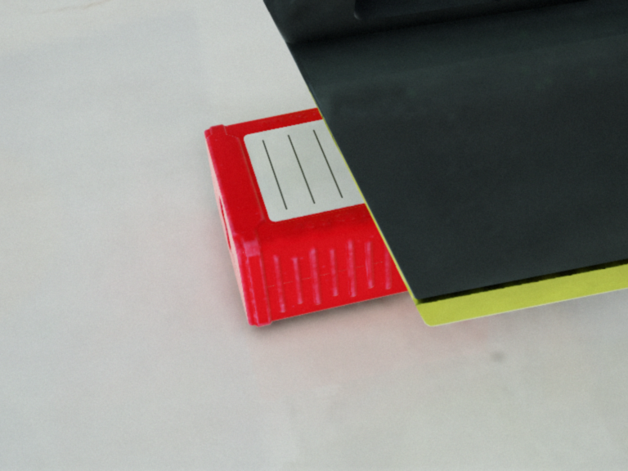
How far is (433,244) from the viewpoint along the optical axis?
111 mm

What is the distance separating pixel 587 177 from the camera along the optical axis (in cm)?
11.0

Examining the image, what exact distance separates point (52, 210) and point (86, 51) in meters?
0.068

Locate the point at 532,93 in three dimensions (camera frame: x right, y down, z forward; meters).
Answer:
(0.023, -0.015, 0.099)

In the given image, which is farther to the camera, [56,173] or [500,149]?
[56,173]

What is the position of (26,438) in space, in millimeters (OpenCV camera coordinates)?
(-48, 34, 156)

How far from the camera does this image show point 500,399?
156 millimetres

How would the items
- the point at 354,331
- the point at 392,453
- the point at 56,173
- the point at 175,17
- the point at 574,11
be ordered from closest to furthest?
the point at 574,11 → the point at 392,453 → the point at 354,331 → the point at 56,173 → the point at 175,17

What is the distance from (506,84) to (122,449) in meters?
0.091

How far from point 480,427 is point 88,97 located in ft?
0.441

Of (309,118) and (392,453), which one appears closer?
(392,453)

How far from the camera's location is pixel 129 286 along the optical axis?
18.2 cm

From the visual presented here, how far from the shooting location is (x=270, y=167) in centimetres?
17.4

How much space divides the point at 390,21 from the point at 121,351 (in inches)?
3.70

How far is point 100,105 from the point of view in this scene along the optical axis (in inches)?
9.14

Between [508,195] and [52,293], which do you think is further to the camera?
[52,293]

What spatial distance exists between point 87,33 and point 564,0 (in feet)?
0.606

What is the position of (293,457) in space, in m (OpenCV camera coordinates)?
(-0.003, 0.035, 0.150)

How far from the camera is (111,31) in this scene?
0.853 ft

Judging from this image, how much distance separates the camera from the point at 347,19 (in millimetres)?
96

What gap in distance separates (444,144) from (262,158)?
0.079 metres

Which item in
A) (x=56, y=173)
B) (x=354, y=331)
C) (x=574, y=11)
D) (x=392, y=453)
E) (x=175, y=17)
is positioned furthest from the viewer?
(x=175, y=17)

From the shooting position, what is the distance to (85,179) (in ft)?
0.687
